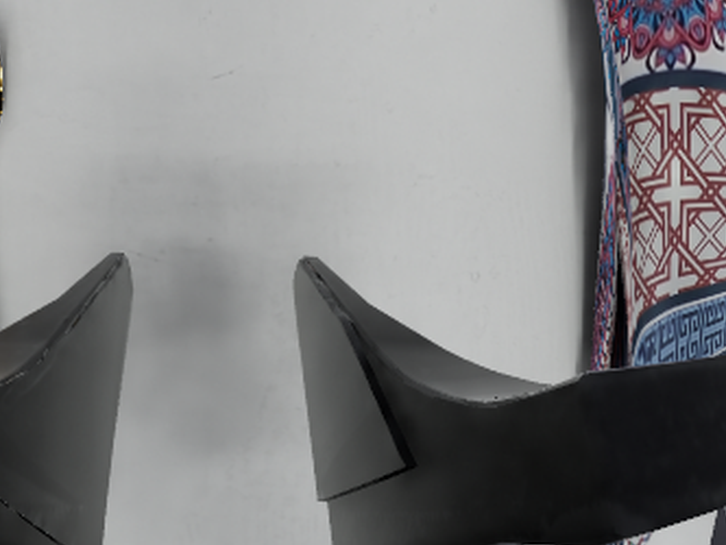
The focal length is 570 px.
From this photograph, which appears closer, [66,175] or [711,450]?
[711,450]

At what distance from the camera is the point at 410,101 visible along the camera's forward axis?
0.774ft

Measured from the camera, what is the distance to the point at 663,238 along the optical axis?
243 mm

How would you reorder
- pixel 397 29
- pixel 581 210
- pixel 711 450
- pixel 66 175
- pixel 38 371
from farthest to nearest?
pixel 581 210 → pixel 397 29 → pixel 66 175 → pixel 38 371 → pixel 711 450

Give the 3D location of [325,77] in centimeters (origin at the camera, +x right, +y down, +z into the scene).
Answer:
(-1.3, -8.0, 22.6)

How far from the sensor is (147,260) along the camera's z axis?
0.689ft

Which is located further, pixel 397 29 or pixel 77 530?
pixel 397 29

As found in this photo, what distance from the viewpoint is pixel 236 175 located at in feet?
0.715

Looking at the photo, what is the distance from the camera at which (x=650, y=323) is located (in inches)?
9.72

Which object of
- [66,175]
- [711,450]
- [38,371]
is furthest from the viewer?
[66,175]

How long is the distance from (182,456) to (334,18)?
0.193 meters

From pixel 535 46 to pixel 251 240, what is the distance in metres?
0.161

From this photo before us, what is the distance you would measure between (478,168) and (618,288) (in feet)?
0.285

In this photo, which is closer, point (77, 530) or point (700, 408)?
point (700, 408)

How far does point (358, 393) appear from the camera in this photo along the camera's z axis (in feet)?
0.308

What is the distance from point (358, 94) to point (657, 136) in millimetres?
141

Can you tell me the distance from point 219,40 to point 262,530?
207mm

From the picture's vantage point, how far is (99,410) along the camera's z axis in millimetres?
108

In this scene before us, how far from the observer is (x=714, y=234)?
9.18 inches

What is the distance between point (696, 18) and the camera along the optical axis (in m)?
0.227

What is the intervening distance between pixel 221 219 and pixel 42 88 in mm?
92

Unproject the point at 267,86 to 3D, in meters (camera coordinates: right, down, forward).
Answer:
(-0.037, -0.075, 0.220)

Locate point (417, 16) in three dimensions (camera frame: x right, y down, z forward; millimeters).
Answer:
(28, -111, 236)
